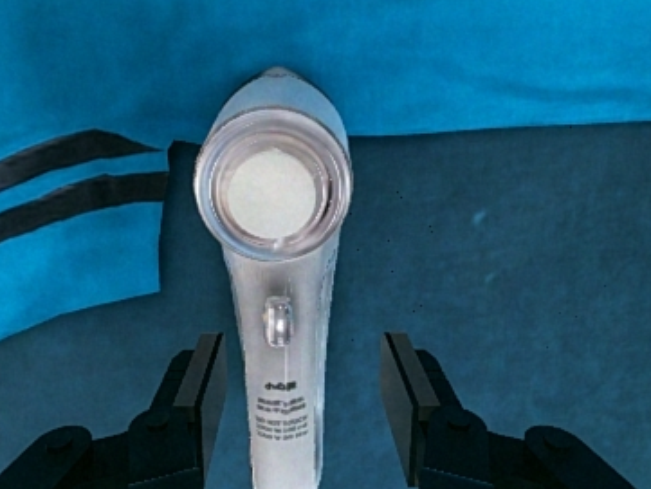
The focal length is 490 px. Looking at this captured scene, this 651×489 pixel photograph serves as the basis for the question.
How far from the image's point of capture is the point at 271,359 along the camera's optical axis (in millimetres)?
204

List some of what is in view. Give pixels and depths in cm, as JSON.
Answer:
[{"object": "white steamer", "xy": [271, 334], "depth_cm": 19.3}]

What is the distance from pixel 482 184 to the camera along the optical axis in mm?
278

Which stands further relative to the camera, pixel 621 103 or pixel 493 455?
pixel 621 103

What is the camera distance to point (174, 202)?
27.0cm

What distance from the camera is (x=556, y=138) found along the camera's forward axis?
272mm

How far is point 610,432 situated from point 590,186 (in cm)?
16.1

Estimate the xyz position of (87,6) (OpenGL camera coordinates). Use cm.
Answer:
(-12.3, 12.3, -23.1)

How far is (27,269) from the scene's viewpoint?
0.894 feet

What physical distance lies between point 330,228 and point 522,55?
0.16 metres

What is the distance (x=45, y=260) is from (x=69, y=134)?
0.08 m

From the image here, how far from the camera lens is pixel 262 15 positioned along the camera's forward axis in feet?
0.78

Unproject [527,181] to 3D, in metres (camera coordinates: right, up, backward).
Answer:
(0.112, 0.037, -0.279)

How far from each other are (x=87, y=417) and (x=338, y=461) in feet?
0.53

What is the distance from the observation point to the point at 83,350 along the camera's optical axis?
29.6 cm

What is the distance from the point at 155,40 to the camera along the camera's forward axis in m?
0.24

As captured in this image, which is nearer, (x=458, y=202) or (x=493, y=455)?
(x=493, y=455)
